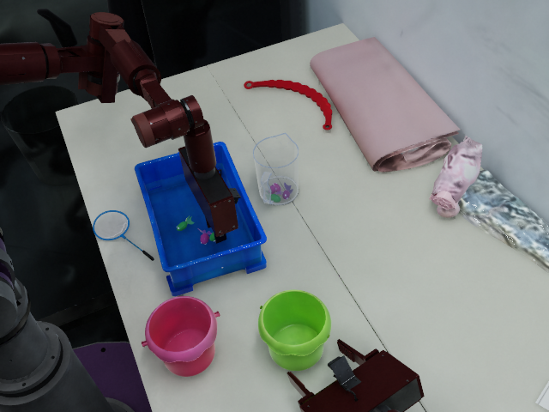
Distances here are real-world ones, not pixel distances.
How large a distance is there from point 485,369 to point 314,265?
0.360 m

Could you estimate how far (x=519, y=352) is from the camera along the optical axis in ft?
3.585

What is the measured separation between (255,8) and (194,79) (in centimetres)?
65.8

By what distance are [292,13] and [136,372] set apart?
126.4 centimetres

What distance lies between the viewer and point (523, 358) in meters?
1.085

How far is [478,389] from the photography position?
3.456ft

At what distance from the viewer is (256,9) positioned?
220.8cm

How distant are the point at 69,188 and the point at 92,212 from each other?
3.719 feet

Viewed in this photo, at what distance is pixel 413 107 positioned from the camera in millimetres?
1461

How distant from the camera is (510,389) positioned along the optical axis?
1050mm

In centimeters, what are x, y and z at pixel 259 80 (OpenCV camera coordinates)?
(-3.8, -32.2, 164.3)

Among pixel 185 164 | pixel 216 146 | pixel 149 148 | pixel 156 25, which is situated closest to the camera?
pixel 185 164

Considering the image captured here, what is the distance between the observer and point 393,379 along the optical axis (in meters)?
0.936

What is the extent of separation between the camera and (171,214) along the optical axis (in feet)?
4.428

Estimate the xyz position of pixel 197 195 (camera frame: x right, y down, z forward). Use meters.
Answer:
(-0.139, -0.019, 1.162)

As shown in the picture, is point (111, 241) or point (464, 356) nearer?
point (464, 356)
